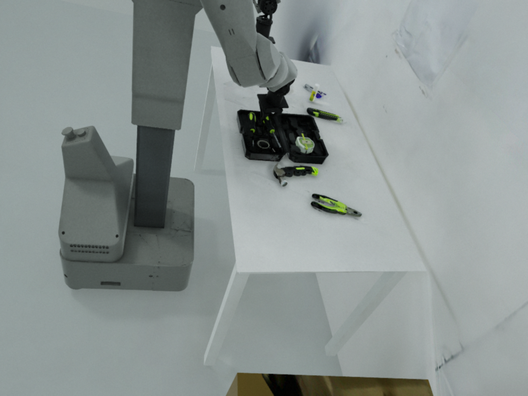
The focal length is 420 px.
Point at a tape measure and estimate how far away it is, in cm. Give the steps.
Position in the image: (303, 142)
Opposite edges: (297, 137), (311, 151)
Size in pixels = √((311 − 297)² + (151 − 137)²) = 20 px
True size ≈ 7.5 cm
Distance = focal length × true size / size in pixels = 420 × 7.5 / 20 = 157.5 cm
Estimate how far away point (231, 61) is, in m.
0.914
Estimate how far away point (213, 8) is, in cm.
83.5
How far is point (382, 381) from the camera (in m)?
1.093
